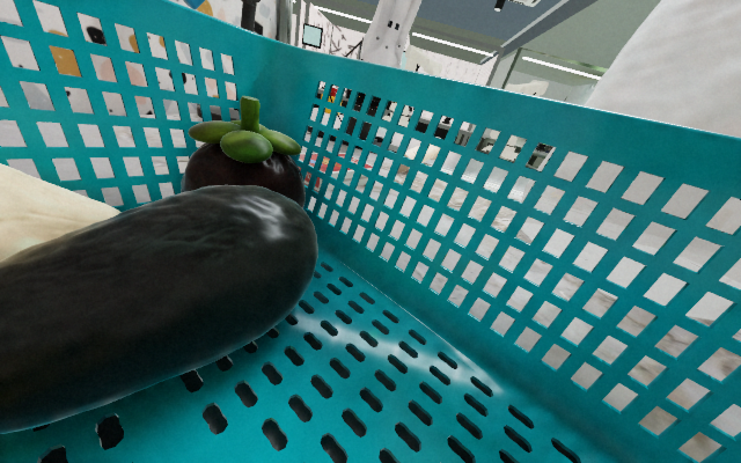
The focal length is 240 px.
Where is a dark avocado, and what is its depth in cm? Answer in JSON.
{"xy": [241, 283], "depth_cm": 6.3}
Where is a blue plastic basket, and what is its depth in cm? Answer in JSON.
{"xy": [594, 433], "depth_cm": 9.0}
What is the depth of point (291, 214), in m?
0.082
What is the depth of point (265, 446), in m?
0.066
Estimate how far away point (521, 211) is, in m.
0.098
